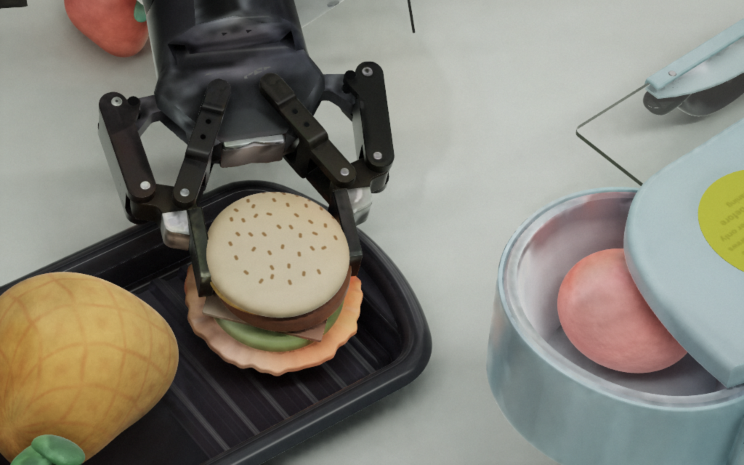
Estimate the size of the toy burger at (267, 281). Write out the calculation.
True span ≈ 8.5 cm
Edge pixels: (239, 199), (298, 370)
Span in pixels = √((298 - 239)² + (370 - 199)²) = 181 px
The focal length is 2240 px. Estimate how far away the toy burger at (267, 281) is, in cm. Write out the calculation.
Distance from the camera = focal length × true span / span in pixels = 2240 × 8.5 / 181 = 105.2 cm
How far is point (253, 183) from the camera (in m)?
1.13
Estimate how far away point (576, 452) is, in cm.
87.3
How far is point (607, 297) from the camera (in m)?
0.88
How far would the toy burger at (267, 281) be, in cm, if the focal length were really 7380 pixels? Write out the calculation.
Distance from the camera = focal length × true span / span in pixels = 7380 × 8.5 / 181 = 346.6 cm
